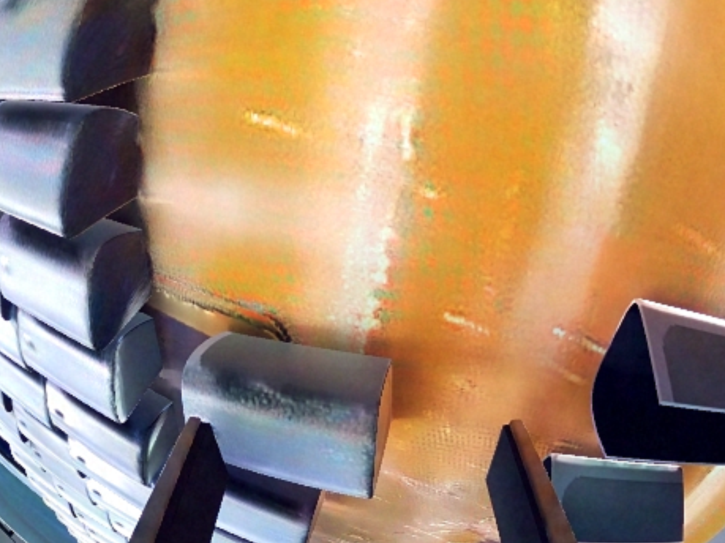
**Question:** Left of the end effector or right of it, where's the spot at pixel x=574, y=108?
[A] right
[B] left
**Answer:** [A]

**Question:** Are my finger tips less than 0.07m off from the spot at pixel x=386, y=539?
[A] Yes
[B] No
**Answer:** [B]

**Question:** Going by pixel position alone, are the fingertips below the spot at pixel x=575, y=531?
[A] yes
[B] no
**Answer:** [B]

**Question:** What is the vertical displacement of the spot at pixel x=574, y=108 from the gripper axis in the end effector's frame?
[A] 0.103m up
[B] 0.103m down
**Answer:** [A]

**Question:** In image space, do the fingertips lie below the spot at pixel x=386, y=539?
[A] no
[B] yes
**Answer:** [A]

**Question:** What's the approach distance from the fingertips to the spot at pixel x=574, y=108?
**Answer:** 0.014m

